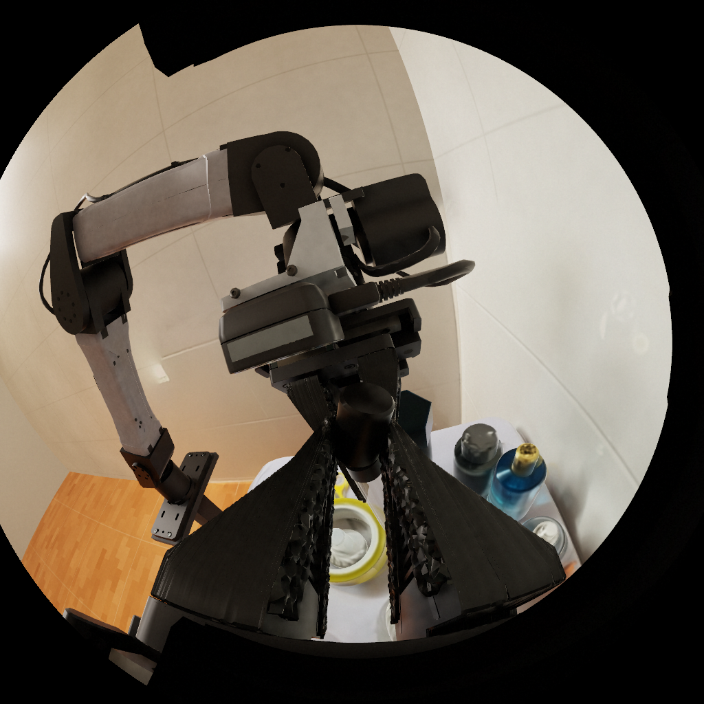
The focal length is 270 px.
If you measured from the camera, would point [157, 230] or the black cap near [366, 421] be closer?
black cap near [366, 421]
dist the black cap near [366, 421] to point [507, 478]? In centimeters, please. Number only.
24
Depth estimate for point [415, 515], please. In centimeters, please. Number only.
4
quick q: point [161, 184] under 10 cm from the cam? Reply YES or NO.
NO
